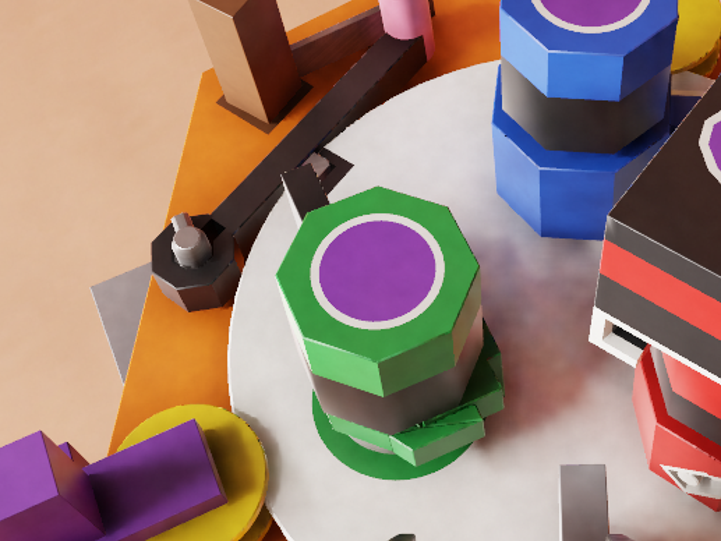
1. Of the green black octagonal cylinder located at (413, 357) and the spot at pixel (395, 89), which has the smaller depth?
green black octagonal cylinder located at (413, 357)
2. The green black octagonal cylinder located at (413, 357) from the purple branching block located at (49, 517), distance? Measure in inches.
3.0
3. Guess how far the purple branching block located at (49, 517) is from the lens. Measure in inches.
10.1
4. what is distance of the blue cylinder located at (615, 31) to the camera
Measure in inches.
9.7
5. What's farther from the viewpoint: the spot at pixel (94, 308) or the spot at pixel (580, 207)?
spot at pixel (94, 308)
6. Give me the depth of the spot at pixel (492, 477). Measure in inches.
10.8
